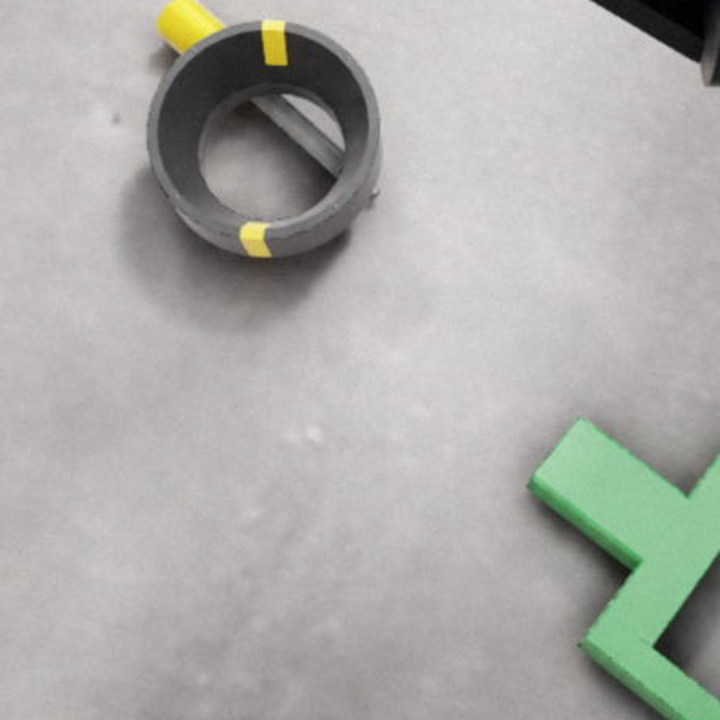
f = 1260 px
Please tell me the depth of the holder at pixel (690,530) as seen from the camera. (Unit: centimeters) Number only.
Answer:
31.3
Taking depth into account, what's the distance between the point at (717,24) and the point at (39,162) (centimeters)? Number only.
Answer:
25.0
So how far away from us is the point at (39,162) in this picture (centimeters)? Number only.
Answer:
36.2
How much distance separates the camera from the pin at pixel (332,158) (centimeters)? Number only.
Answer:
35.6
